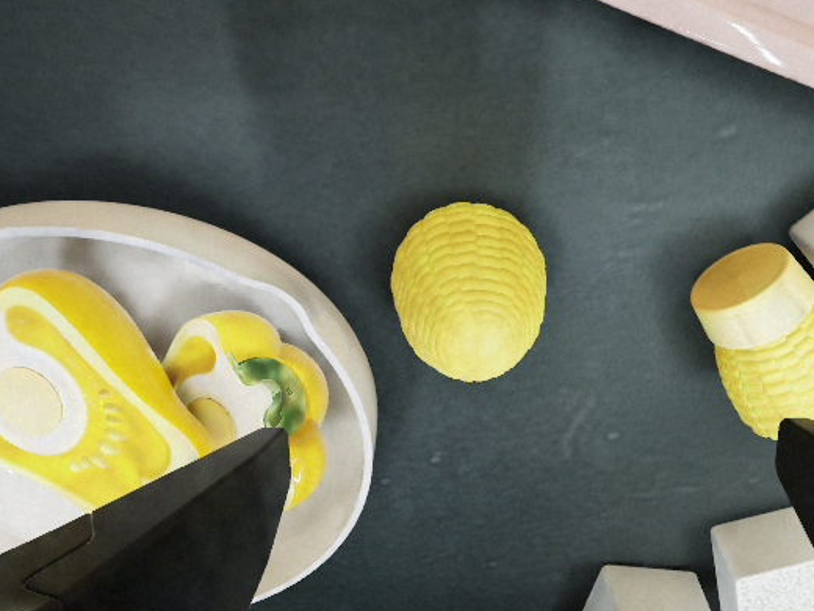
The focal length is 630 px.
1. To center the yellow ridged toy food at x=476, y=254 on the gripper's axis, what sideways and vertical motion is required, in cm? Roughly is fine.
1 cm left and 3 cm up
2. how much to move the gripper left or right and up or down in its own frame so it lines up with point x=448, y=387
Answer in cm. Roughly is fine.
2 cm left and 2 cm down
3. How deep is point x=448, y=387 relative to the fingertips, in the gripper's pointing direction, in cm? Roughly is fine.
7 cm
